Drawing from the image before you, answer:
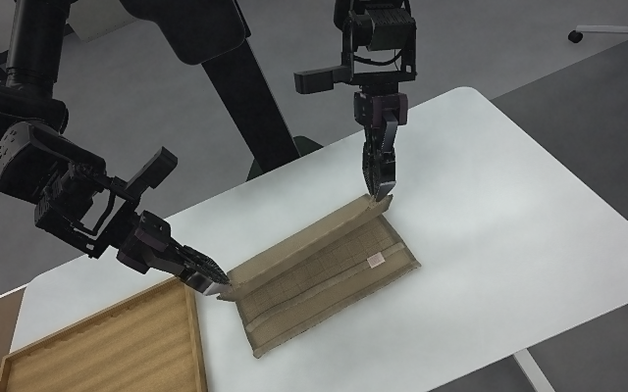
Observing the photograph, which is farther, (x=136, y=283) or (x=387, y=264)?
(x=136, y=283)

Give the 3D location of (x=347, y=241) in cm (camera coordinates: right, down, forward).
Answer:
(6.6, 8.9, 82.5)

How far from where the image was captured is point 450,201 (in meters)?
0.820

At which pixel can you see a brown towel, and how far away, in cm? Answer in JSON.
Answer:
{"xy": [308, 290], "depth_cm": 77.8}

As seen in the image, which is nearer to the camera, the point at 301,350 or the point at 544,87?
the point at 301,350

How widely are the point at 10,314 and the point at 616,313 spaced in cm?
200.2

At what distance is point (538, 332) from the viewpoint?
24.50 inches

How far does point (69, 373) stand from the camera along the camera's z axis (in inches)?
32.16

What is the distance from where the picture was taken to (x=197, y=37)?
0.982 meters

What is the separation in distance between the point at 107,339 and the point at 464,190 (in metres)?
0.769

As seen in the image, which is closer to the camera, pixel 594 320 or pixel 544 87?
pixel 594 320

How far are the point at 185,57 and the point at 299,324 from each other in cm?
68.4

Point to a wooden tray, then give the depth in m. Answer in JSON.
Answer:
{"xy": [89, 321], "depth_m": 0.875}

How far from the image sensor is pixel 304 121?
2.437 metres

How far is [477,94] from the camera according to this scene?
3.261ft

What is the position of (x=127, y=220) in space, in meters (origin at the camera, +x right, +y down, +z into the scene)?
(-0.254, 0.033, 0.572)

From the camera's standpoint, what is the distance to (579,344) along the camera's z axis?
4.287 ft

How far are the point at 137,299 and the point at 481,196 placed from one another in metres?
0.723

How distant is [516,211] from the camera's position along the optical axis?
2.504ft
